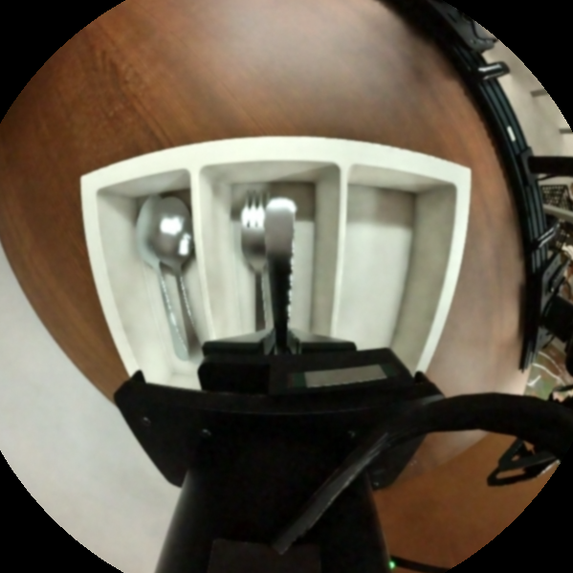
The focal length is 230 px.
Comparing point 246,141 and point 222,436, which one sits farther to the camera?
point 246,141

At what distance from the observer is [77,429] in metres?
0.207

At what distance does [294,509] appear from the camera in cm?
2.7

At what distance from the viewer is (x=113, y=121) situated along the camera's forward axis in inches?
5.72

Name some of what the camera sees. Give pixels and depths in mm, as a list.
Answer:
- silver spoon (165, 228): 173 mm
- silver utensil (279, 221): 124 mm

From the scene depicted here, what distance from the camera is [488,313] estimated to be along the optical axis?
0.237 metres

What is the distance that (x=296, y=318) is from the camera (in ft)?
0.754

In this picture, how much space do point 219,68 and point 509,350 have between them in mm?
610

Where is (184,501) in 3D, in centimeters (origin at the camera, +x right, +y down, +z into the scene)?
(-2.3, 4.9, 3.1)

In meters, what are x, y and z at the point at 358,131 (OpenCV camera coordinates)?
(0.065, -0.140, 0.163)

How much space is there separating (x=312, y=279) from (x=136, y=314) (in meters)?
0.186

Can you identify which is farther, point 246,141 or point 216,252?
point 216,252

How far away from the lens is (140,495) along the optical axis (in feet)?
0.711

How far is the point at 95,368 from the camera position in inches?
10.69

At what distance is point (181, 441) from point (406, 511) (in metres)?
0.871

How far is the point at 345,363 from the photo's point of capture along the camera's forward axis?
0.066 metres

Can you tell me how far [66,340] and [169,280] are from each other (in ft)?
0.927

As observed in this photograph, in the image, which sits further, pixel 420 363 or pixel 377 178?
pixel 420 363
